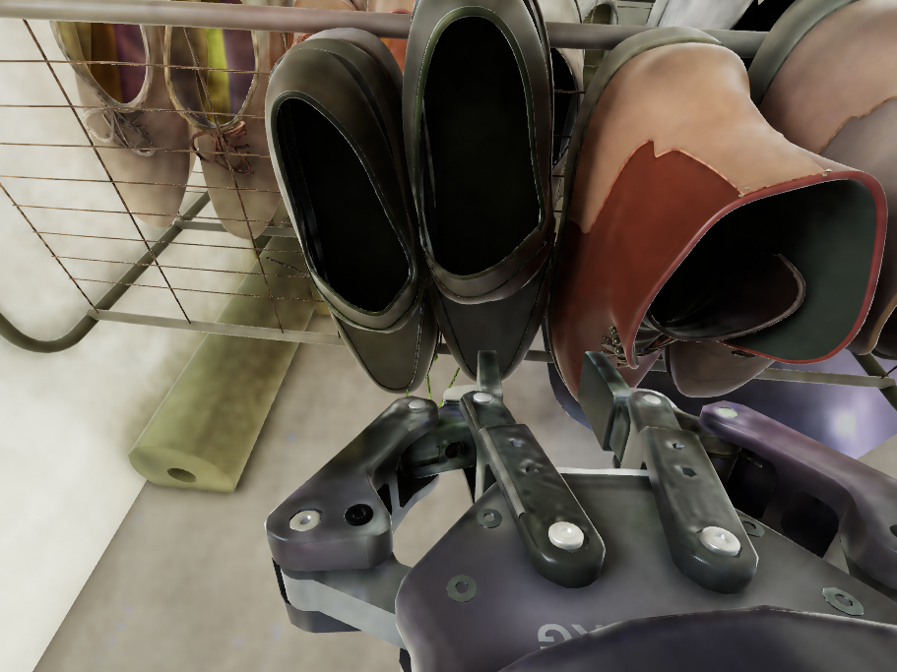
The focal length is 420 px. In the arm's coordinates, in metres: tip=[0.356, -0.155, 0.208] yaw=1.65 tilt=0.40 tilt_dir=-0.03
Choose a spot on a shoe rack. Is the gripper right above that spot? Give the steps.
Shoe rack: pixel (251, 22)
Spot straight below the gripper: (520, 177)
Offset right in the image ≈ -0.175 m
Offset up in the image ≈ 0.080 m
Image right, in the arm's axes = (cos(yaw), sin(yaw)) = (cos(1.65), sin(1.65)) = (-0.079, 0.997)
Image up, in the arm's axes = (-sin(yaw), cos(yaw)) = (-0.997, -0.079)
Move = offset right * image right + offset up * image up = -0.175 * (-0.079, 0.997) + 0.080 * (-0.997, -0.079) = (-0.066, -0.181) m
New position = tip + move = (0.356, -0.155) + (-0.066, -0.181) = (0.290, -0.336) m
Length of the move = sqrt((-0.066)^2 + (-0.181)^2) = 0.193 m
Lined up (within 0.02 m)? 0.193 >= 0.02, so no
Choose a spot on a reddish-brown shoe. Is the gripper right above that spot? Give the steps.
Reddish-brown shoe: pixel (656, 119)
Spot straight below the gripper: (520, 177)
Offset right in the image ≈ 0.054 m
Offset up in the image ≈ 0.057 m
Image right, in the arm's axes = (cos(yaw), sin(yaw)) = (cos(1.65), sin(1.65)) = (-0.079, 0.997)
Image up, in the arm's axes = (-sin(yaw), cos(yaw)) = (-0.997, -0.079)
Move = offset right * image right + offset up * image up = 0.054 * (-0.079, 0.997) + 0.057 * (-0.997, -0.079) = (-0.061, 0.049) m
New position = tip + move = (0.356, -0.155) + (-0.061, 0.049) = (0.295, -0.106) m
Length of the move = sqrt((-0.061)^2 + 0.049^2) = 0.078 m
Lined up (within 0.02 m)? 0.078 >= 0.02, so no
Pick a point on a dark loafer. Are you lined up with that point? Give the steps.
Dark loafer: pixel (452, 108)
Spot straight below the gripper: (520, 177)
Offset right in the image ≈ -0.047 m
Offset up in the image ≈ 0.042 m
Image right, in the arm's axes = (cos(yaw), sin(yaw)) = (cos(1.65), sin(1.65)) = (-0.079, 0.997)
Image up, in the arm's axes = (-sin(yaw), cos(yaw)) = (-0.997, -0.079)
Move = offset right * image right + offset up * image up = -0.047 * (-0.079, 0.997) + 0.042 * (-0.997, -0.079) = (-0.038, -0.050) m
New position = tip + move = (0.356, -0.155) + (-0.038, -0.050) = (0.318, -0.205) m
Length of the move = sqrt((-0.038)^2 + (-0.050)^2) = 0.063 m
Lined up (within 0.02 m)? 0.063 >= 0.02, so no
